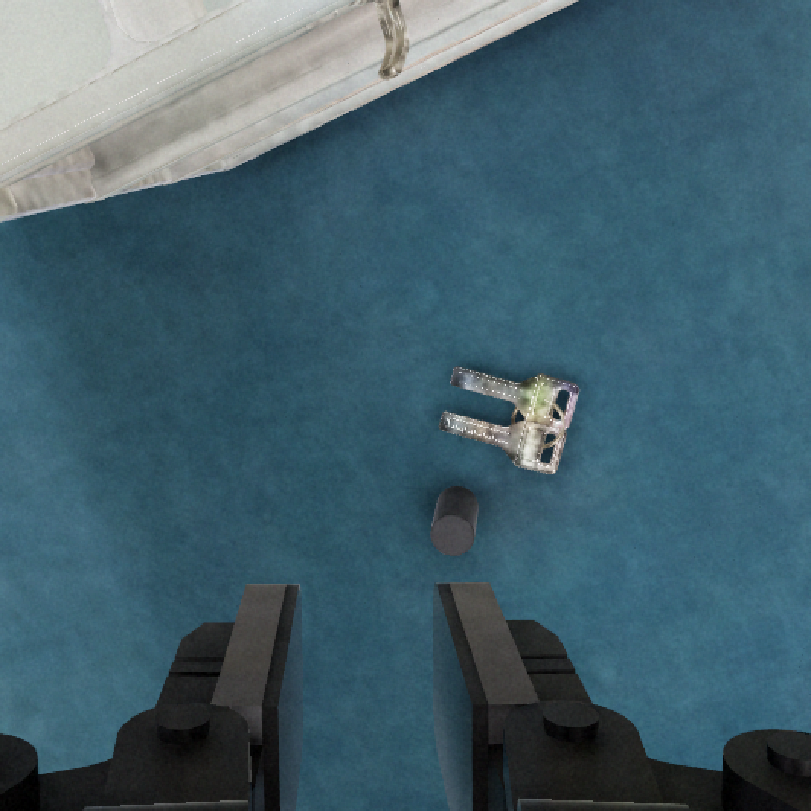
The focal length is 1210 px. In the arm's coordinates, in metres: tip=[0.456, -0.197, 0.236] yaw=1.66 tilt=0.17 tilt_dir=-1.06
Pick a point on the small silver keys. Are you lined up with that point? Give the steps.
Small silver keys: at (541, 398)
Going straight down, the gripper lands at: (473, 283)
Error right in the picture ≈ 0.024 m
Error up in the picture ≈ -0.039 m
Picture right, in the arm's axes = (cos(yaw), sin(yaw)) = (cos(1.66), sin(1.66)) = (-0.089, 0.996)
Picture up, in the arm's axes = (-sin(yaw), cos(yaw)) = (-0.996, -0.089)
Move = error right × picture right + error up × picture up = 0.024 × (-0.089, 0.996) + (-0.039) × (-0.996, -0.089) = (0.037, 0.027) m
Target = tip + move = (0.456, -0.197) + (0.037, 0.027) = (0.493, -0.170) m
Length of the move = √(0.037² + 0.027²) = 0.046 m
Lined up (within 0.02 m)? 0.046 ≥ 0.02, so no
